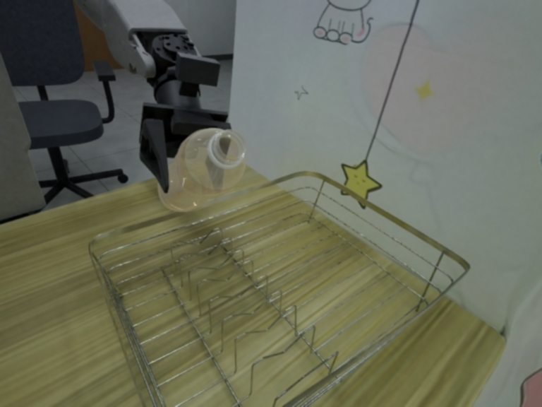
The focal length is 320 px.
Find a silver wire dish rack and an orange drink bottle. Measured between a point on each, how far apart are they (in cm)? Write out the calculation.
Silver wire dish rack: pixel (458, 257), depth ≈ 43.3 cm
Orange drink bottle: pixel (207, 152), depth ≈ 27.1 cm
Offset across the image ≈ 32.7 cm
Depth offset = 43.3 - 27.1 = 16.2 cm
Total distance = sqrt(offset across the image^2 + depth offset^2) = sqrt(32.7^2 + 16.2^2) = 36.5 cm
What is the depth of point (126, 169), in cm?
211.9
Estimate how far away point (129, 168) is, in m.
2.130
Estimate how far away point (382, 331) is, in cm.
46.3
